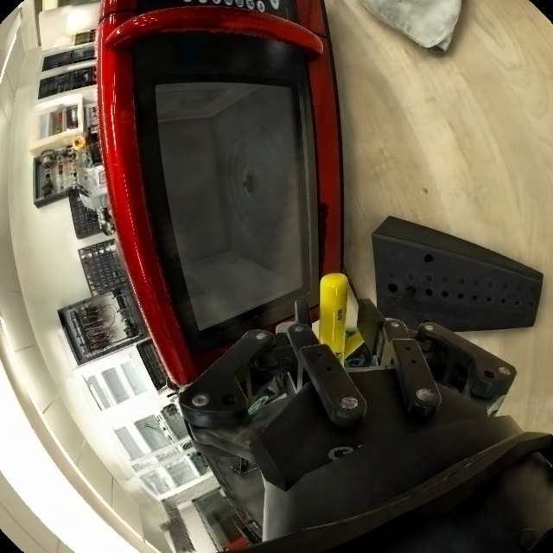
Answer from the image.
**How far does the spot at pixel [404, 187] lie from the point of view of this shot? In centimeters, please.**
~26.4cm

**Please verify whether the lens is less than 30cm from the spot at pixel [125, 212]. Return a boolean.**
true

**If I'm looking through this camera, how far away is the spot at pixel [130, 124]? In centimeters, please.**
~15.5cm

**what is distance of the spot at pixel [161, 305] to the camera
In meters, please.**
~0.219m

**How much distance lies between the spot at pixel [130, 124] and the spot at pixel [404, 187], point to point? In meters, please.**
~0.287m

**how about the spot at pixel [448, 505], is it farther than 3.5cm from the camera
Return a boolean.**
false

